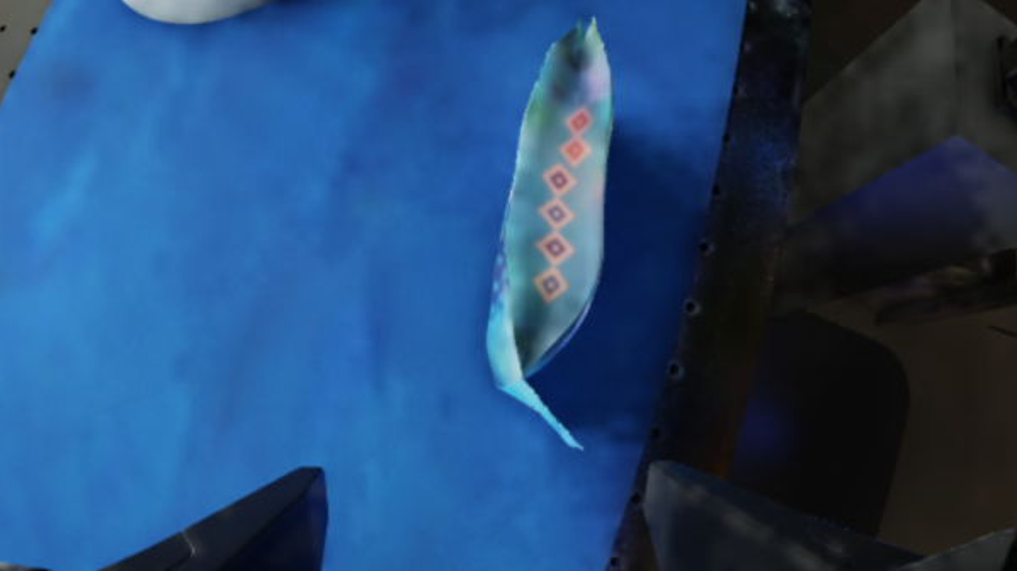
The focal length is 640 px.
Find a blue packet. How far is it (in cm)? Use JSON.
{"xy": [545, 218], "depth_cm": 20.5}
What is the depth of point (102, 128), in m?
0.28
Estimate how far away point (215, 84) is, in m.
0.28
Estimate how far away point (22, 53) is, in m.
0.28
